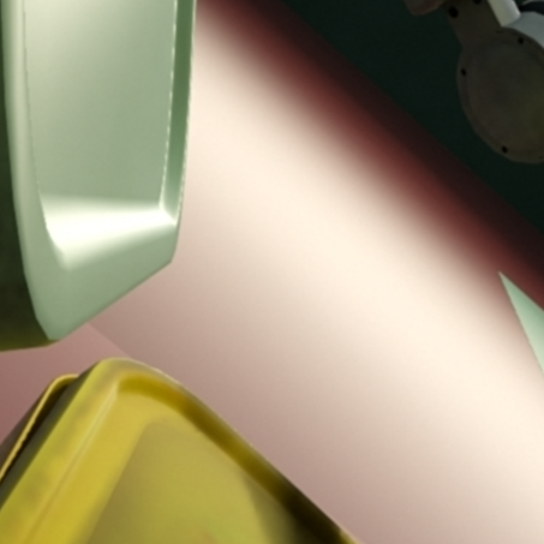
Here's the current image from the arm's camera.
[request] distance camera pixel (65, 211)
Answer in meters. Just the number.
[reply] 0.189
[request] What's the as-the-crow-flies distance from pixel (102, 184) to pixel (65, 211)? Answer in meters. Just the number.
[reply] 0.052
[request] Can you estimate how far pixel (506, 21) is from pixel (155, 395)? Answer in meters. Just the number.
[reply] 0.230
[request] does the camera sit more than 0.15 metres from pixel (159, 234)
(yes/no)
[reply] yes
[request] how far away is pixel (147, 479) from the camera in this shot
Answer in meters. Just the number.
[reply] 0.516
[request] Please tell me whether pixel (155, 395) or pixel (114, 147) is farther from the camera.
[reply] pixel (155, 395)
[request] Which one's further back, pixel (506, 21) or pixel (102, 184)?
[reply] pixel (506, 21)
